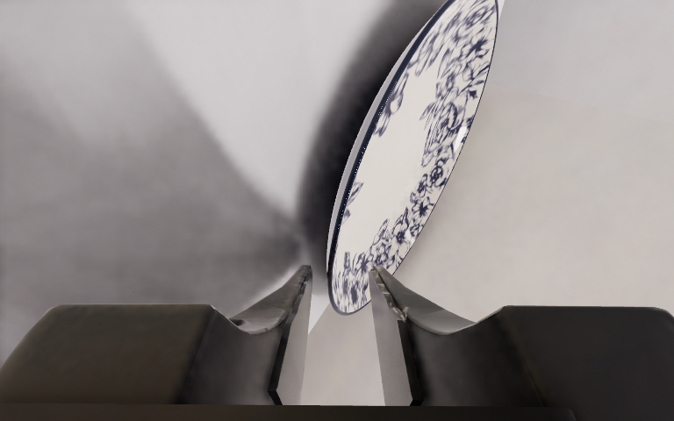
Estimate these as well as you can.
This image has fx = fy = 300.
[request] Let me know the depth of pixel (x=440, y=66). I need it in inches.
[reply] 7.5
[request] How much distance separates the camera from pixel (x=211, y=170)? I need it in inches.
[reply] 3.4
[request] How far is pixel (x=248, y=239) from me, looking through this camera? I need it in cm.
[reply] 11.6
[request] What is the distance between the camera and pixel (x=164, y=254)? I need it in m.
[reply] 0.087
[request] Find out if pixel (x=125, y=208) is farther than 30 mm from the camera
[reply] yep
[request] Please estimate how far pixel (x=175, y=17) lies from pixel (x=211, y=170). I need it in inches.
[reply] 1.5
